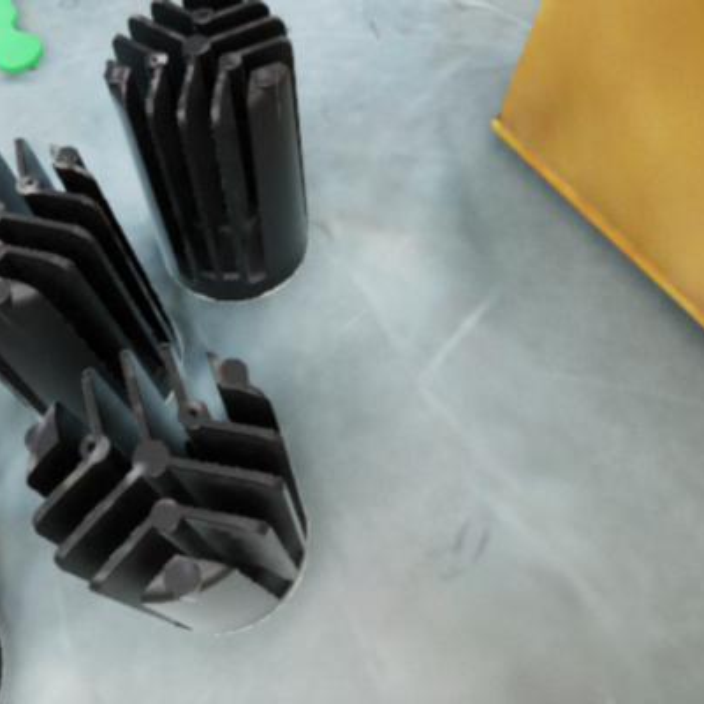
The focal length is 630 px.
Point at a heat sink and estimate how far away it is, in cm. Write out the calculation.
Pixel: (212, 189)
Edges: (132, 157), (300, 142)
Span in pixels = √((300 - 132)² + (157 - 142)²) = 169 px
True span ≈ 4.3 cm
Distance from the camera = focal length × true span / span in pixels = 630 × 4.3 / 169 = 16.0 cm
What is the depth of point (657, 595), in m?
0.156
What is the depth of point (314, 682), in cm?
15.4
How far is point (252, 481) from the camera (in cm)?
10.0
